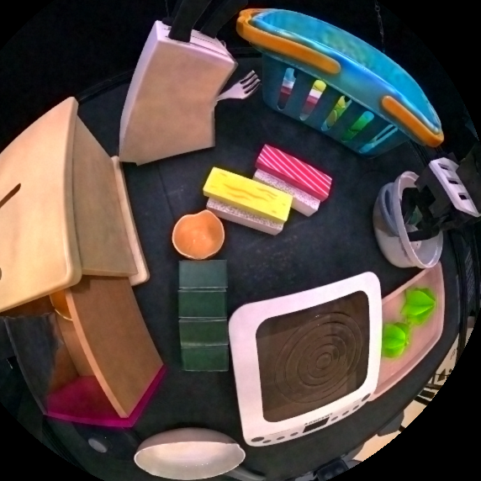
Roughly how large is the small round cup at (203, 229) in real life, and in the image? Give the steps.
Actual span ≈ 4.3 cm
Edge pixels: (180, 253), (216, 217)
Span in the image = √((216 − 180)² + (253 − 217)²) = 51 px
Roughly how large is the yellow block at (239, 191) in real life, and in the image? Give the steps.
Actual span ≈ 7.4 cm
Edge pixels: (206, 179), (289, 210)
Span in the image = √((289 − 206)² + (210 − 179)²) = 89 px
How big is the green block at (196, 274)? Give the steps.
Actual span ≈ 3.5 cm
Edge pixels: (179, 274), (226, 274)
Span in the image = 226 − 179 = 47 px
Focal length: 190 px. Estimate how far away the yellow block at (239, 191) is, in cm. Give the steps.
Distance from the camera = focal length × actual span ÷ span in the image = 190 × 7.4 ÷ 89 = 15.8 cm
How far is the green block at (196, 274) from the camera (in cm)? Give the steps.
Distance from the camera = focal length × actual span ÷ span in the image = 190 × 3.5 ÷ 47 = 14.1 cm
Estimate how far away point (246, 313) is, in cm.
13.2
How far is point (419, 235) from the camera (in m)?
0.103
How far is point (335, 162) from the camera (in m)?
0.205
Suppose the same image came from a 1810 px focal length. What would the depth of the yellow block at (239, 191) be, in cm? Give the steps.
Distance from the camera = focal length × actual span ÷ span in the image = 1810 × 7.4 ÷ 89 = 150.5 cm
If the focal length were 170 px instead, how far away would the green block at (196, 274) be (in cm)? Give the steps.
Distance from the camera = focal length × actual span ÷ span in the image = 170 × 3.5 ÷ 47 = 12.7 cm
